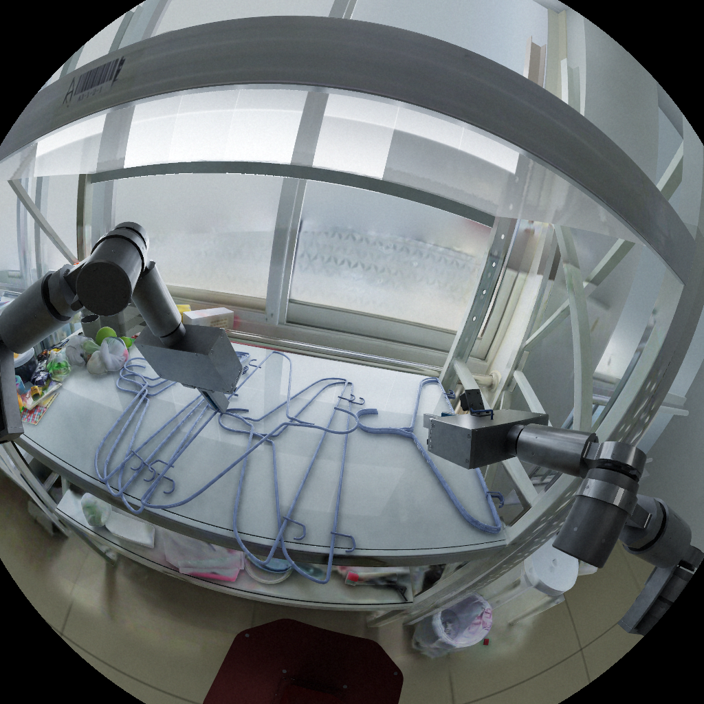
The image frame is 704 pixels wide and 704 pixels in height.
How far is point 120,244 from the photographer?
0.168m

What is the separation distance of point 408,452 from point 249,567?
20.37 inches

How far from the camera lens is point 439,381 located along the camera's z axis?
0.726 m

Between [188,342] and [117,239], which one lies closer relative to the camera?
[117,239]

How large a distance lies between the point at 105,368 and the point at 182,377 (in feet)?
1.065

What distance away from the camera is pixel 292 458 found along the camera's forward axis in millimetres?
429

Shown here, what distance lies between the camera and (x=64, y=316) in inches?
7.01

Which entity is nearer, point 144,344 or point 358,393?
point 144,344

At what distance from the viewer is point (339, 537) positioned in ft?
1.052

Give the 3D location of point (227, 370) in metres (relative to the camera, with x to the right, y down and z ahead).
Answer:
(-0.159, 0.023, 0.336)

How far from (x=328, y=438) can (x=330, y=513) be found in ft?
0.508

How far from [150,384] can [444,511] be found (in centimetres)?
60.7

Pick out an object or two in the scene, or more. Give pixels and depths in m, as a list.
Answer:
- translucent green bag (61, 361): 0.401 m
- waste bin (465, 625): 0.667 m
- lilac hanger (425, 453): 0.479 m

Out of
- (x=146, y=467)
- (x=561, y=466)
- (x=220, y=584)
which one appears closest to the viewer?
(x=561, y=466)

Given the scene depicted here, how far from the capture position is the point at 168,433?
0.397m

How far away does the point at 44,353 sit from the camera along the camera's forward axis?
404 millimetres

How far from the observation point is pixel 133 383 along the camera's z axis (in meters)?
0.468

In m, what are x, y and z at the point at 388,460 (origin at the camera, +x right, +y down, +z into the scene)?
(0.064, 0.191, 0.465)
